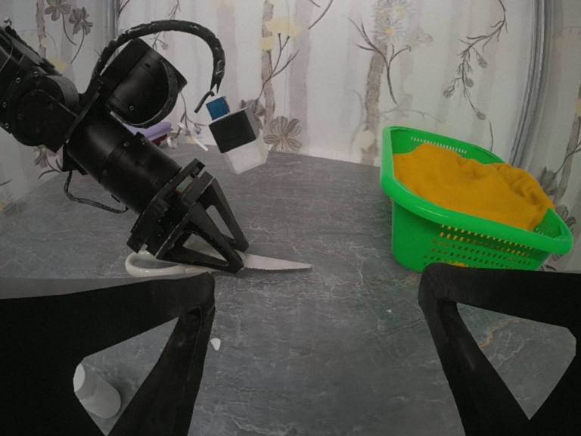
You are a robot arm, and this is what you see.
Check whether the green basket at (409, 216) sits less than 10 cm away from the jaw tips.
No.
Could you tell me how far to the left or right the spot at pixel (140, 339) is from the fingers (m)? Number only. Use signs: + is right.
-0.145
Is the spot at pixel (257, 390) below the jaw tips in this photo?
Yes.
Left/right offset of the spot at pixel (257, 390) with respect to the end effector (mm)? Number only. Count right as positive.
-35
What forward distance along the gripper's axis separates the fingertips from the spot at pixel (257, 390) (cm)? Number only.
5.9
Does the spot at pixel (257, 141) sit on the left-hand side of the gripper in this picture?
Yes.
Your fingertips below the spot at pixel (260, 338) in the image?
No.
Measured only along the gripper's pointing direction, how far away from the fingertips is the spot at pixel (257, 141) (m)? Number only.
0.124
